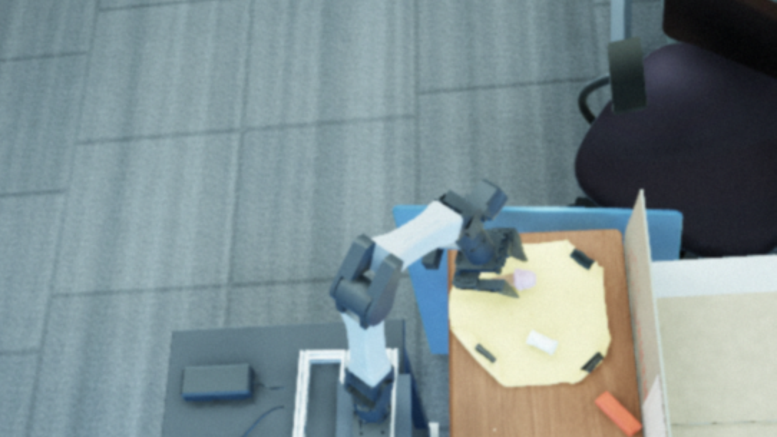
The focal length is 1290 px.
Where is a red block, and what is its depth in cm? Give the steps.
Location: (614, 413)
Edge pixels: (600, 396), (636, 432)
Size in the image = sqrt((636 - 600)**2 + (432 - 396)**2) = 51 px
Real size ~ 8.8 cm
Depth = focal length * real size / size in the image = 1290 * 8.8 / 51 = 222.6 cm
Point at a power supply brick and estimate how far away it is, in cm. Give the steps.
Location: (234, 386)
Edge pixels: (180, 384), (252, 381)
Size in the image = sqrt((252 - 180)**2 + (384 - 381)**2) = 72 px
Real size ~ 14.2 cm
Depth = focal length * real size / size in the image = 1290 * 14.2 / 72 = 254.4 cm
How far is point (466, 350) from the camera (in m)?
2.420
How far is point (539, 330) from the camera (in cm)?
241.2
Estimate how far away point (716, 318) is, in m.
2.334
